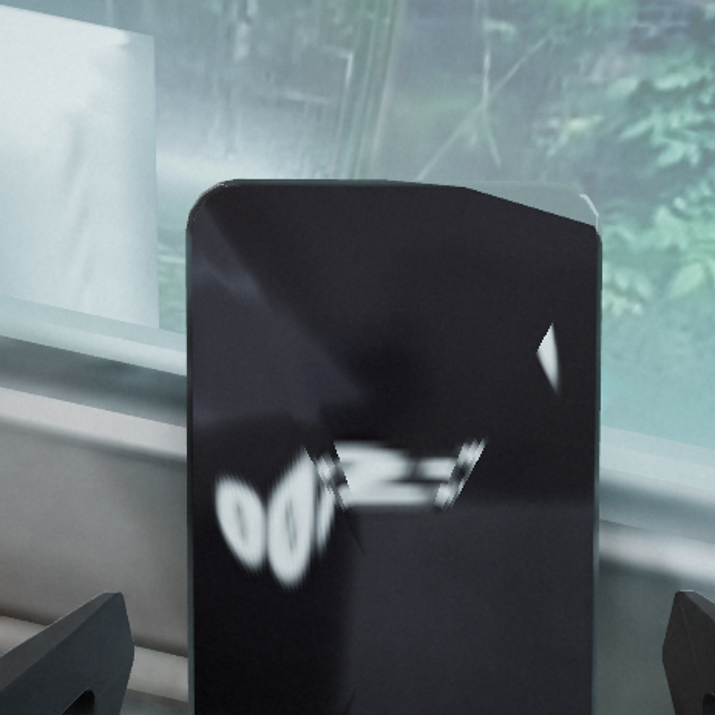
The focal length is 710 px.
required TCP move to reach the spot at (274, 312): 2.1 cm to the left, 4.2 cm up, 2.8 cm forward
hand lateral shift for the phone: 1.0 cm to the right
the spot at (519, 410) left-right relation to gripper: right
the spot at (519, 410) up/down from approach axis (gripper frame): 2.7 cm up
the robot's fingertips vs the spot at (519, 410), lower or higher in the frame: lower
